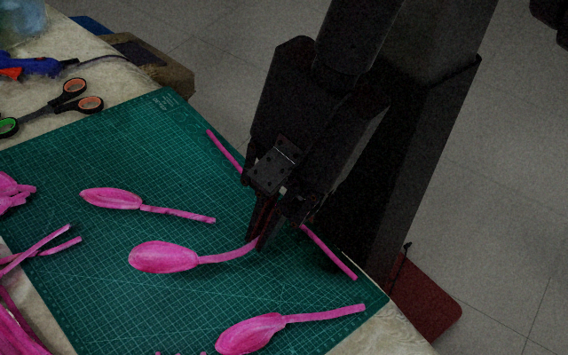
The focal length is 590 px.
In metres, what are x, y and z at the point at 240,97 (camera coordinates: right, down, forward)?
(-0.147, -0.275, 2.015)

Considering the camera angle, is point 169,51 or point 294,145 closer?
point 294,145

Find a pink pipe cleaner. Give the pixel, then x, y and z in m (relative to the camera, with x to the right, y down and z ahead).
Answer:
(332, 256), at (0.056, 0.090, 0.676)

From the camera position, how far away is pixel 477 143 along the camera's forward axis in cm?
198.6

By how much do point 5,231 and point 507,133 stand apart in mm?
1768

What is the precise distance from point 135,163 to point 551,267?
1.33 meters

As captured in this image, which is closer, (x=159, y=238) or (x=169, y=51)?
(x=159, y=238)

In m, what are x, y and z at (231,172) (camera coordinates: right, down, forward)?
(-0.068, -0.006, 0.758)

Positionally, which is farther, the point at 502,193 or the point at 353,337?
the point at 502,193

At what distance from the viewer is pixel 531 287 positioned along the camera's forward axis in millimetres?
1601

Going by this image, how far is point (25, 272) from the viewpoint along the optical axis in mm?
626

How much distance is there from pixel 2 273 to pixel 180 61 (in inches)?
62.67

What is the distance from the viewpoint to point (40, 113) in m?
0.79

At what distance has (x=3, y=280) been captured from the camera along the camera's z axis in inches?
24.42

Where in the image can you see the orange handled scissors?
(76, 106)

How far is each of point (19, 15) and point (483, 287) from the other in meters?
1.29

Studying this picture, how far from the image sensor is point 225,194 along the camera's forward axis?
0.73 metres

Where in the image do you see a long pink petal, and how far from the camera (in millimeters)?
(172, 259), 581 millimeters

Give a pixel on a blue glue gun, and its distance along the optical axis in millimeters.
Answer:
(53, 68), 834 millimeters

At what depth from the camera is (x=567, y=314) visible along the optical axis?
1553 mm

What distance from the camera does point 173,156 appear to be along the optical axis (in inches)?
30.16
